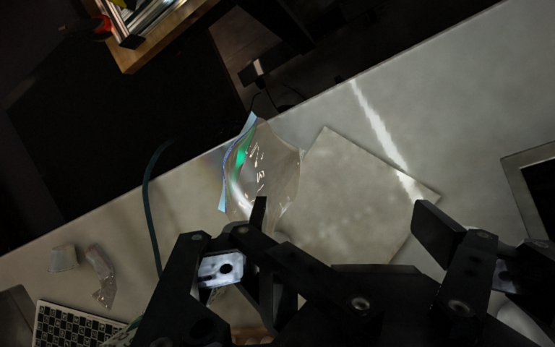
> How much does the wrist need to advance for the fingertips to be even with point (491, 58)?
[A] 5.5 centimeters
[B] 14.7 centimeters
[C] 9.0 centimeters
[B]
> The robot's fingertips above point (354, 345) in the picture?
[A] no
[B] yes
[B]
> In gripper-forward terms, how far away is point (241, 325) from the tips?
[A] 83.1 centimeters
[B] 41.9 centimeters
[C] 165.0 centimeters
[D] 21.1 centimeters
[D]
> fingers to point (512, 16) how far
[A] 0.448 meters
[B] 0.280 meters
[B]
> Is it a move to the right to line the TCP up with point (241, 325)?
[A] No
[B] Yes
[A]
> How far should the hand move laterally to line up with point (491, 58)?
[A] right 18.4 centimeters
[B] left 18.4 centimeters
[A]
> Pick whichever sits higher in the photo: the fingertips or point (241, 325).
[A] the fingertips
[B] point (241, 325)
[A]
